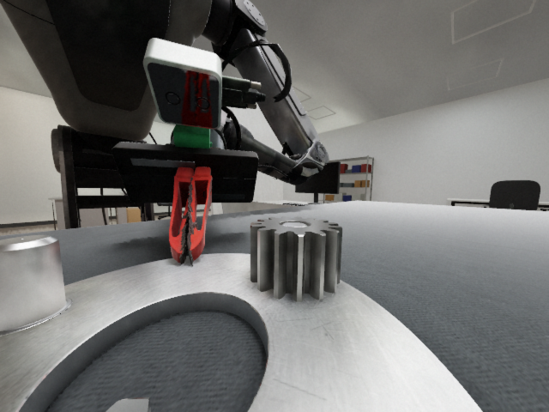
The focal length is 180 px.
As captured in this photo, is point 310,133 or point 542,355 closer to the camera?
point 542,355

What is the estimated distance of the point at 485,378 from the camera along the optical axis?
1.88 inches

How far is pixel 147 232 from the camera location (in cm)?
19.6

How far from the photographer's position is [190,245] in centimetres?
9.6

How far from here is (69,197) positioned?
39.0 cm

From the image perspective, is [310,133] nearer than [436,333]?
No

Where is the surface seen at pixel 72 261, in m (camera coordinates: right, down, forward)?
(-0.135, 0.037, 0.118)

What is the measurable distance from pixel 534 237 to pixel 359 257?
0.233m

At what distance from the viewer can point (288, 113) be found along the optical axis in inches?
16.56

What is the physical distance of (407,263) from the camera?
0.122 meters

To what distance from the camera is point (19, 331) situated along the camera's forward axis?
51mm

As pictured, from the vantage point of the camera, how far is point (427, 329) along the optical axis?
0.064m

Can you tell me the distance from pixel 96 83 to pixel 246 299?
0.494m

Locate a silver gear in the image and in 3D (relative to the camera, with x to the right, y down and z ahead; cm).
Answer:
(295, 275), at (0.8, 2.6, 6.6)

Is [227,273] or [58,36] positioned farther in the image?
[58,36]

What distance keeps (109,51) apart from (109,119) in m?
0.128

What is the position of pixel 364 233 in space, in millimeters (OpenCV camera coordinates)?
(102, 32, 201)

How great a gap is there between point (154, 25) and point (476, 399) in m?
0.530
